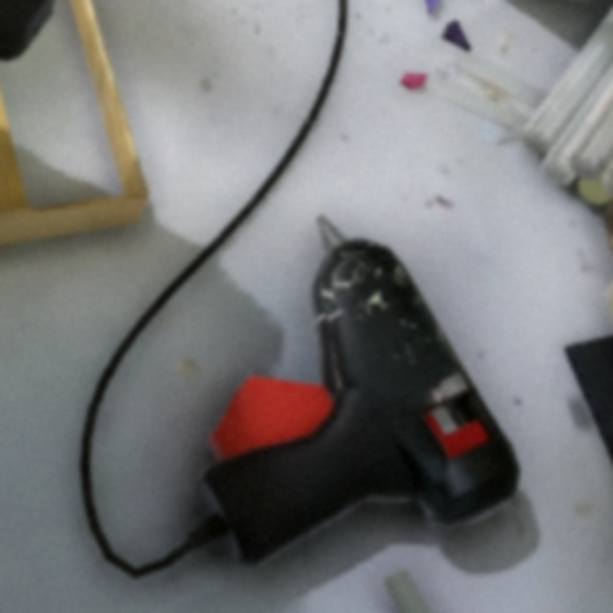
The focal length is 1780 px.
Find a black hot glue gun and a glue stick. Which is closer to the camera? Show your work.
Black hot glue gun: pixel (350, 453), depth ≈ 47.5 cm
Glue stick: pixel (590, 157), depth ≈ 53.8 cm
Depths: 47.5 < 53.8
Closer to the camera: black hot glue gun
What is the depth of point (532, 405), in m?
0.51
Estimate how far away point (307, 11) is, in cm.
57.9
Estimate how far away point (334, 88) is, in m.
0.56
